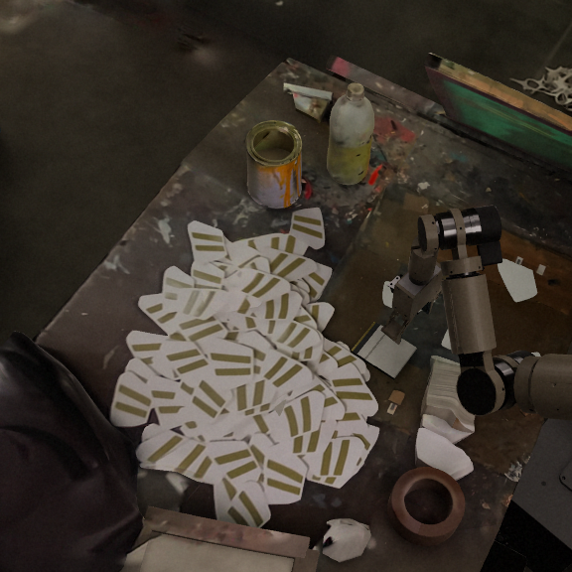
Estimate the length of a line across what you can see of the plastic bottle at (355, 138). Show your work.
Actual span ≈ 8.4 cm
Edges: (329, 136), (372, 140)
Apparent span = sqrt((372 - 329)^2 + (140 - 136)^2) = 43 px
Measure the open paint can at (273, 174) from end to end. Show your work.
Actual span ≈ 17.3 cm
Edges: (273, 120), (273, 208)
Apparent span = 208 - 120 = 88 px
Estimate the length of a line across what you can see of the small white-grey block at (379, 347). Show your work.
Actual span ≈ 9.6 cm
Edges: (362, 336), (405, 364)
Apparent span = sqrt((405 - 362)^2 + (364 - 336)^2) = 51 px
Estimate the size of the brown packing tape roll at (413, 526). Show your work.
Actual span ≈ 12.7 cm
Edges: (408, 542), (443, 470)
Apparent span = sqrt((443 - 408)^2 + (542 - 470)^2) = 80 px
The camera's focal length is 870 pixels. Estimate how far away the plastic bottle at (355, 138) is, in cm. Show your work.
Depth = focal length * actual span / apparent span = 870 * 8.4 / 43 = 170.0 cm
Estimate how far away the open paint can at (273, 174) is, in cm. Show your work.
Depth = focal length * actual span / apparent span = 870 * 17.3 / 88 = 171.0 cm
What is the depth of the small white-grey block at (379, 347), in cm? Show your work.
Depth = focal length * actual span / apparent span = 870 * 9.6 / 51 = 163.8 cm
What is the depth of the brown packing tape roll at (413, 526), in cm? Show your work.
Depth = focal length * actual span / apparent span = 870 * 12.7 / 80 = 138.1 cm
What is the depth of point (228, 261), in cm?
164.8
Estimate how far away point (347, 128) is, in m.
1.673
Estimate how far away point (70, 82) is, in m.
2.960
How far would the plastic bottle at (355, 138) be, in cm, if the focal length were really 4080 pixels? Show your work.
Depth = focal length * actual span / apparent span = 4080 * 8.4 / 43 = 797.0 cm
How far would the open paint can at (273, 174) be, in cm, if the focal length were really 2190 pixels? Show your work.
Depth = focal length * actual span / apparent span = 2190 * 17.3 / 88 = 430.5 cm
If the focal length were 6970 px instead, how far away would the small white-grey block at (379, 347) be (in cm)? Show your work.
Depth = focal length * actual span / apparent span = 6970 * 9.6 / 51 = 1312.0 cm
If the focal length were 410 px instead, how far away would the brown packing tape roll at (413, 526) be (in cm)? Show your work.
Depth = focal length * actual span / apparent span = 410 * 12.7 / 80 = 65.1 cm
